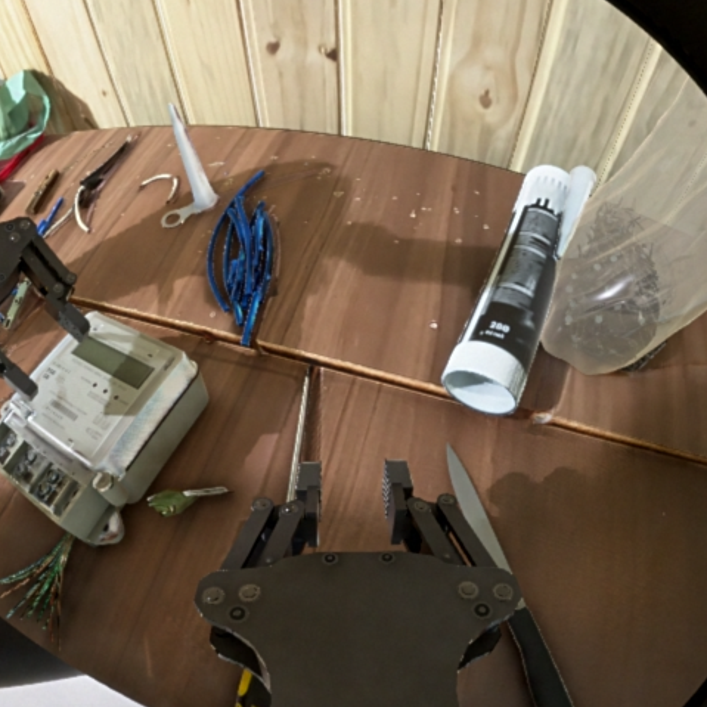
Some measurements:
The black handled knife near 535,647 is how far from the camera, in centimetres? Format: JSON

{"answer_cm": 18.9}

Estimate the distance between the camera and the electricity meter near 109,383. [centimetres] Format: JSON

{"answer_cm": 23.0}

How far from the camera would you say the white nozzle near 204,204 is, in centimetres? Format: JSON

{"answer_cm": 36.1}

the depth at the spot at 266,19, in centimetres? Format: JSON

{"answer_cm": 34.5}

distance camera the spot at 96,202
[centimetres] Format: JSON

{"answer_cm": 38.1}

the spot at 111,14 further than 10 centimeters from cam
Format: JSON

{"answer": true}

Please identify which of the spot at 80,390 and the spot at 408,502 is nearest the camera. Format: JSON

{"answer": "spot at 408,502"}

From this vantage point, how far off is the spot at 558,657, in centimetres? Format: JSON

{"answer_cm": 19.3}

